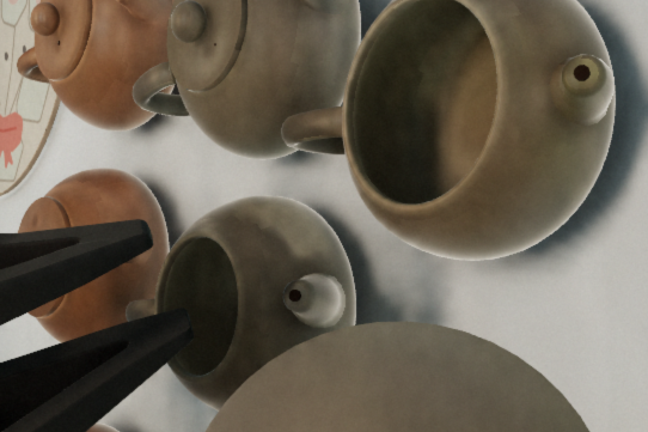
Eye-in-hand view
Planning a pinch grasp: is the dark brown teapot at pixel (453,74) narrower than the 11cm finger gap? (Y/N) Y.
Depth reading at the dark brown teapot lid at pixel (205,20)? Roughly 30cm.
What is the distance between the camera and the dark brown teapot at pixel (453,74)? Roughly 28cm.
